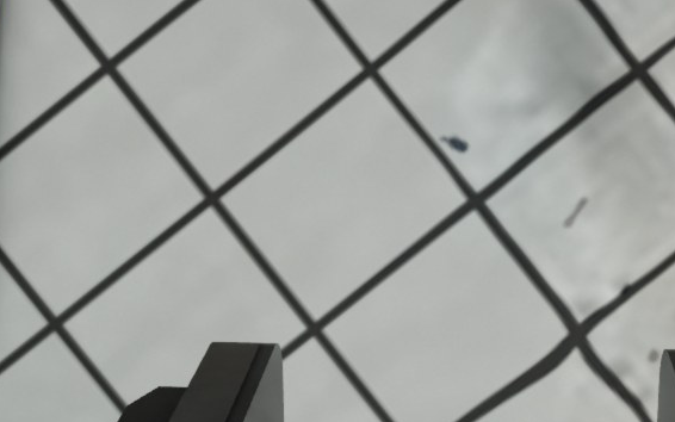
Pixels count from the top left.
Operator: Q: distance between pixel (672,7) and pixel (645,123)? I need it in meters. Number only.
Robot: 0.027
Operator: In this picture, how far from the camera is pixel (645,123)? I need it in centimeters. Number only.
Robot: 33.4
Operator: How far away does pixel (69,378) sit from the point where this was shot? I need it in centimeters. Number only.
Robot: 35.0
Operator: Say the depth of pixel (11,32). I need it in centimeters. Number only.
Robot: 34.3
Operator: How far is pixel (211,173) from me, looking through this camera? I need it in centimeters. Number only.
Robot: 34.3
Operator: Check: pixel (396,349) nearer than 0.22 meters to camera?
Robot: No
